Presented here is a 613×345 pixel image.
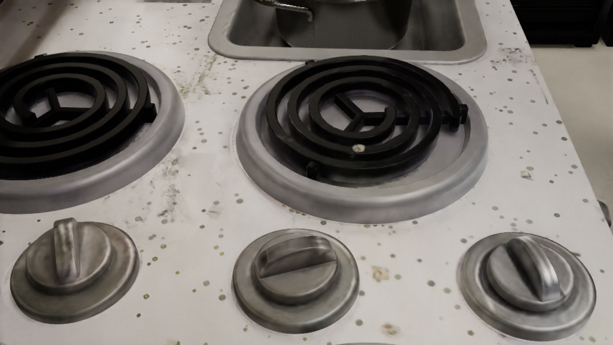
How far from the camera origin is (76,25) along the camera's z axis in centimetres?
42.6

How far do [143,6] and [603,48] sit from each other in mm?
1358

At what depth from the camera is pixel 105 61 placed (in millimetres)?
358

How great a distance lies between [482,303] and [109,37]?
30.6 cm

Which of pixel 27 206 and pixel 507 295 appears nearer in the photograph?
pixel 507 295

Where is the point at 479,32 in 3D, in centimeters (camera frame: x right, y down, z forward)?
(11.7, -9.5, 40.6)

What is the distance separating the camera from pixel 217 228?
278 millimetres

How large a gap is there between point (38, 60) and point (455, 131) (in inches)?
9.69

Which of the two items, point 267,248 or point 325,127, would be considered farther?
point 325,127

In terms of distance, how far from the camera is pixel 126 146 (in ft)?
1.03

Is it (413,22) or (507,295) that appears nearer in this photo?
(507,295)

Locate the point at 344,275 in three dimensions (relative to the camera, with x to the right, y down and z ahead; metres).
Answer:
(0.016, 0.043, 0.249)

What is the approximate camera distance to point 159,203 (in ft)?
0.95

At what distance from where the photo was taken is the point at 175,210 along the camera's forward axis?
0.29 metres

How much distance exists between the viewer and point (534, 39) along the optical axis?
1469mm

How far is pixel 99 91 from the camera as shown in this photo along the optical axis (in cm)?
33.2

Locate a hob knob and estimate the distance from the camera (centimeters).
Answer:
[293, 260], 24.1 centimeters

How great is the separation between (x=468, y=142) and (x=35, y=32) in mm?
307
